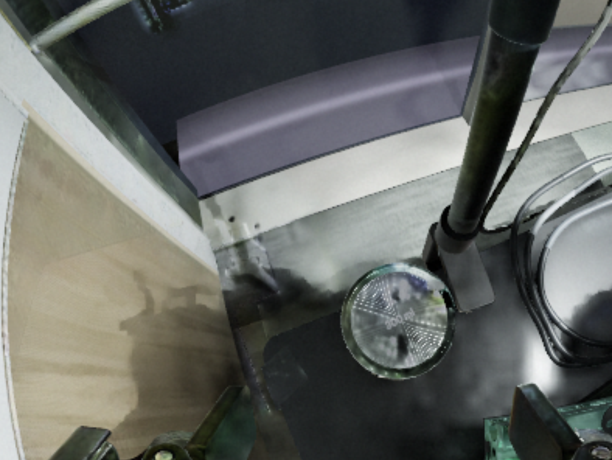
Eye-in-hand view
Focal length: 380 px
the metal cylindrical container at pixel (x=398, y=317) / the point at (x=261, y=345) distance	107.5 cm.
distance from camera to the metal cylindrical container at pixel (x=398, y=317)	18.7 cm.
larger camera distance the point at (x=269, y=213) or the point at (x=344, y=448)	The point at (x=269, y=213).
